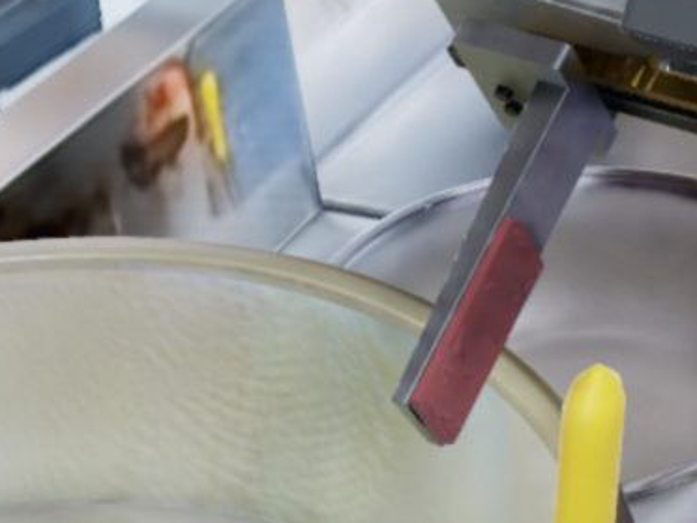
Would you say pixel <416, 398> or pixel <208, 180> is farther from the camera?
Pixel <208, 180>
which one closer to camera, pixel <682, 278> or pixel <103, 486>?
Pixel <103, 486>
What's the camera's distance to pixel <156, 77>? Report lengths in centimetres. A rough figure will do.
101 centimetres
Pixel <371, 417> — depth? Report lengths in centimetres. A rough figure will do.
66 centimetres
From the viewpoint of this shot, is pixel <355, 325> under 40 centimetres away?
No
Could you tell me how far apart pixel <371, 417> and pixel <103, 486> really are? Report lengths in centimetres. A rough figure will do.
11 centimetres
